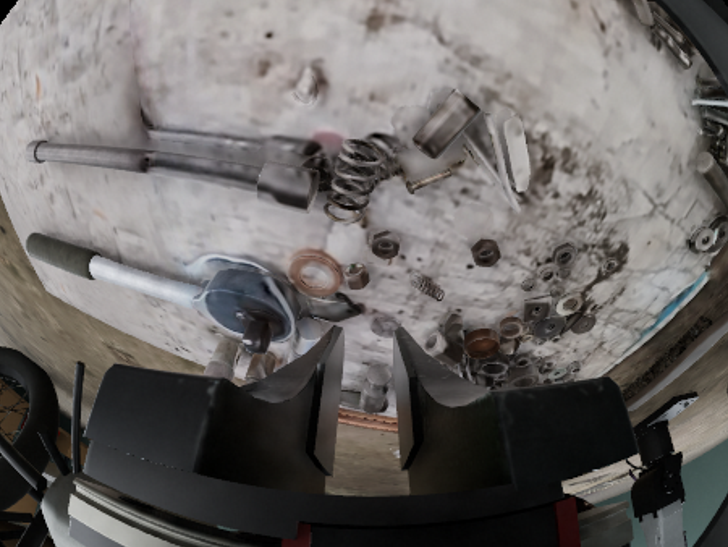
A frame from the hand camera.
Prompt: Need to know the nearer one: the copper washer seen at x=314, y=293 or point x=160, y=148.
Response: point x=160, y=148

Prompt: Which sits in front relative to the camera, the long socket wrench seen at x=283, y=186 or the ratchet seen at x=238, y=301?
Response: long socket wrench

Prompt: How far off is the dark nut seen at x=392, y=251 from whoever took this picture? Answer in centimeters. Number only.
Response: 15.3

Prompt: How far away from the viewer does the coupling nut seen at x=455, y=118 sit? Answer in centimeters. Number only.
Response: 10.1

